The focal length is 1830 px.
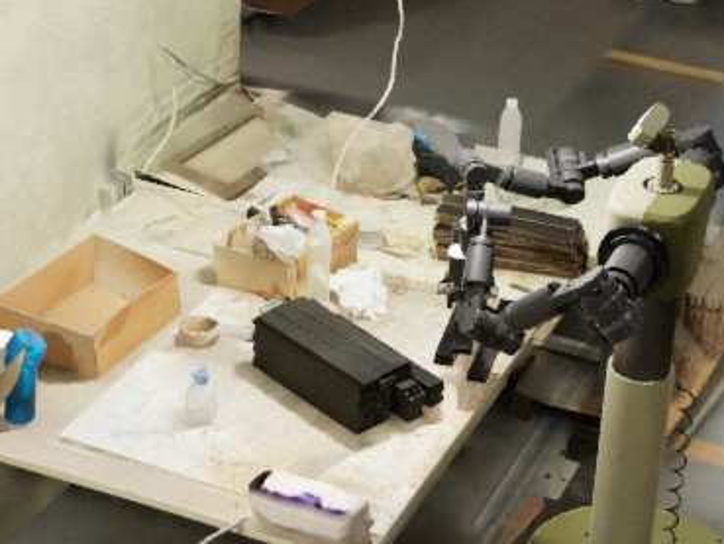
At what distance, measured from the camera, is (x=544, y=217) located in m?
4.95

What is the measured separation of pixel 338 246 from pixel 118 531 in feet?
3.65

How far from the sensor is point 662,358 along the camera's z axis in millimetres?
4264

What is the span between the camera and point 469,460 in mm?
5645

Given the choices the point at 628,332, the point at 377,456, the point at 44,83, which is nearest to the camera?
the point at 628,332

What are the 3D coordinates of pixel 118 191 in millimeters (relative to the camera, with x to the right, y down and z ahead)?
(-696, -230, 5216)

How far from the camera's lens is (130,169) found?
17.625ft

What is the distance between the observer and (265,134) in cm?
564.9

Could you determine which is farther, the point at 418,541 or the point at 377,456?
the point at 418,541

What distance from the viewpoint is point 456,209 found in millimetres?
5009

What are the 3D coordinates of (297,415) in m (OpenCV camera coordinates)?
(-0.154, 0.340, 4.341)

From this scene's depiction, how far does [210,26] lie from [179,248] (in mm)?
908

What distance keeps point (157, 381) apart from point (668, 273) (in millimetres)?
1276

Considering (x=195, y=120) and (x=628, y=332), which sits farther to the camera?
(x=195, y=120)

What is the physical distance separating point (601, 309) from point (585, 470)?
190.1cm

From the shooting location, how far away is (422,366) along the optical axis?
14.912 ft

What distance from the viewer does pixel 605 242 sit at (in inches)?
158.01
